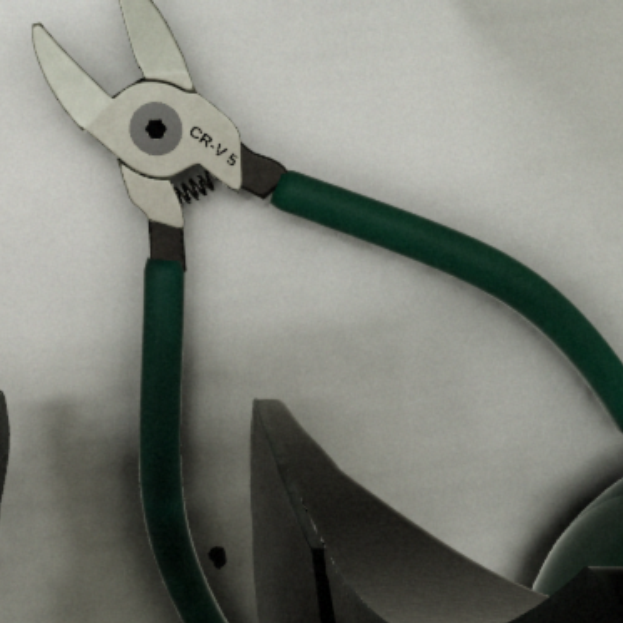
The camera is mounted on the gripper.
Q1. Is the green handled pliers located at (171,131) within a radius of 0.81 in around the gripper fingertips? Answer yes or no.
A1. No

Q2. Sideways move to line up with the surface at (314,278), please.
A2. Right: 1.2 in

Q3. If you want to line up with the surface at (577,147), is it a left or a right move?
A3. Right

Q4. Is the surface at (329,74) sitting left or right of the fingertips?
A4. Right

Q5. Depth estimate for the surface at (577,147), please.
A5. 6.7 in

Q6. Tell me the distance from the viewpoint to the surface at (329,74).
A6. 6.5 in

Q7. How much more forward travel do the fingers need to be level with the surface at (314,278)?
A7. 1.3 in

